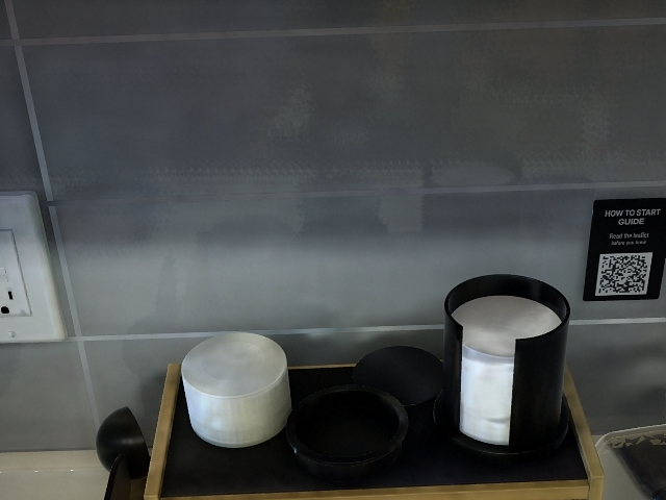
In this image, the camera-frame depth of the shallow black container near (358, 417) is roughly 0.617 metres.
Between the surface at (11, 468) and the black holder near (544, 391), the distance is 0.385 metres.
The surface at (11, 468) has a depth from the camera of 0.726 metres.
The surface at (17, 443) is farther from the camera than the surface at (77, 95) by 0.143 metres.
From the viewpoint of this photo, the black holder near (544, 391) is 0.566 metres away.
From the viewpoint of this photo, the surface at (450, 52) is 0.579 metres away.
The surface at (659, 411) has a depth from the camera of 0.720 metres.
